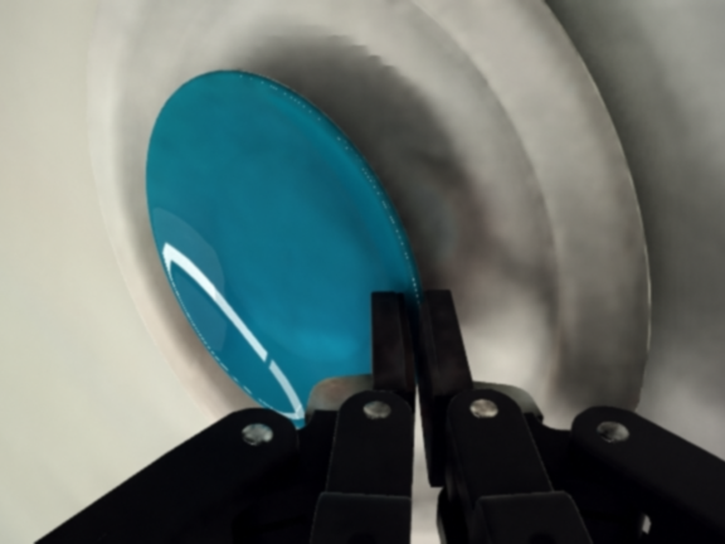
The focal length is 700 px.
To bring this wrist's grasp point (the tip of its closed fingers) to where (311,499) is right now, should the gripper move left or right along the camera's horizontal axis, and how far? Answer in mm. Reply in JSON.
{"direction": "left", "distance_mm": 19}

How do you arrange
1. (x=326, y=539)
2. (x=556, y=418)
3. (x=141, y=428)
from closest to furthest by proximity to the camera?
(x=326, y=539) → (x=556, y=418) → (x=141, y=428)

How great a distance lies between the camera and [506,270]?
153 millimetres

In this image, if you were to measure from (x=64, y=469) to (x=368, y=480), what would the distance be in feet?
1.23

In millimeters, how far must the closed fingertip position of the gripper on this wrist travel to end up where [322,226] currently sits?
33

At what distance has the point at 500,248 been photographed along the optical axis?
15.2 cm

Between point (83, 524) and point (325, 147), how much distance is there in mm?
89

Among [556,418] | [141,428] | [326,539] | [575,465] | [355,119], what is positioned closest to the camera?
[326,539]

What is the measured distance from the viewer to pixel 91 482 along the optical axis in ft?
1.28

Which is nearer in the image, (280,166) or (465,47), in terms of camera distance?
(465,47)

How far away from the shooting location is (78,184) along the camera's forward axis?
270mm

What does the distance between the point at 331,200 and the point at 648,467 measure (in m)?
0.09

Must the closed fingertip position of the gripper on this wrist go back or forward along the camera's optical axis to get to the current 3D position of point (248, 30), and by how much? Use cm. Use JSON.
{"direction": "forward", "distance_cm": 2.3}

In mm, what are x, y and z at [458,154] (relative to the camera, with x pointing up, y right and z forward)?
(25, 21, 150)

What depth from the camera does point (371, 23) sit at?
15.2 centimetres

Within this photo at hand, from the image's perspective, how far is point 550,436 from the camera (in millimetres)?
112

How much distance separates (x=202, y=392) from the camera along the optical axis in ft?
0.75

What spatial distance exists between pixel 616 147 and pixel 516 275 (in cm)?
4.5

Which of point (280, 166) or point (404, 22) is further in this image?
point (280, 166)

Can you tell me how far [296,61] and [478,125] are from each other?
0.05m

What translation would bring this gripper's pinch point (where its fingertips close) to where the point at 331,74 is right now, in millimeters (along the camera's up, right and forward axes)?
(58, -18, 11)

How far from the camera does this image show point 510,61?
11.6 centimetres

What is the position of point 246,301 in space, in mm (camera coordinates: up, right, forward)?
(-9, -34, 201)

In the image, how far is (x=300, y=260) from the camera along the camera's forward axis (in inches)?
6.97

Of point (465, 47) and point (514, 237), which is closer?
point (465, 47)

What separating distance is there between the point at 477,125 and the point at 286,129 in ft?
0.14

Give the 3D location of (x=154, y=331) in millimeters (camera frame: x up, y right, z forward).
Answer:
(-20, -70, 234)
